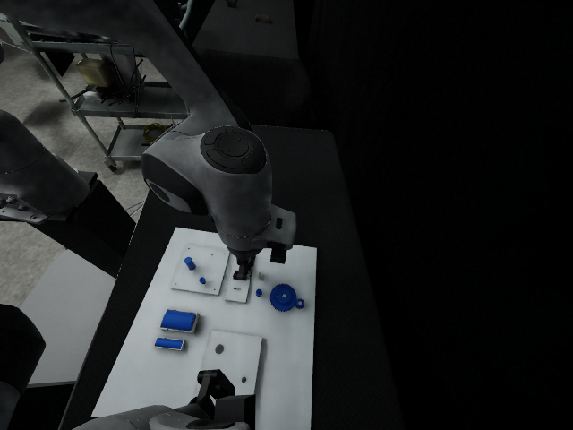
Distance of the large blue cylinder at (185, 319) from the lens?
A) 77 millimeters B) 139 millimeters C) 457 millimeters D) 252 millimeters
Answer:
C
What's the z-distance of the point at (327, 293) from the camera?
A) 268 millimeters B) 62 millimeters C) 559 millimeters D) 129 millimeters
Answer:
C
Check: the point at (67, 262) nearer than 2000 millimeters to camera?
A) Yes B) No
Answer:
A
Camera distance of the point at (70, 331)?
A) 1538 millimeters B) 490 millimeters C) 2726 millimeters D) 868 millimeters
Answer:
D
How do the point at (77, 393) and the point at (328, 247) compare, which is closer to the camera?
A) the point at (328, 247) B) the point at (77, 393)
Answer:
B
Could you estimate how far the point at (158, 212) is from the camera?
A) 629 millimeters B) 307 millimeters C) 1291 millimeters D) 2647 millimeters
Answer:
A
